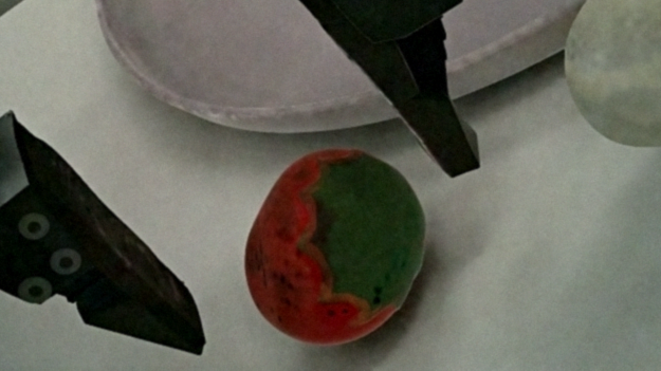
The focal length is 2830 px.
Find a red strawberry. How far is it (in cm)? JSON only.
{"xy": [333, 275], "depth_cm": 62.0}
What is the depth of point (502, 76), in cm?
66.5
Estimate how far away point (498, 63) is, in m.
0.660
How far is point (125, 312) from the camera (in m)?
0.630
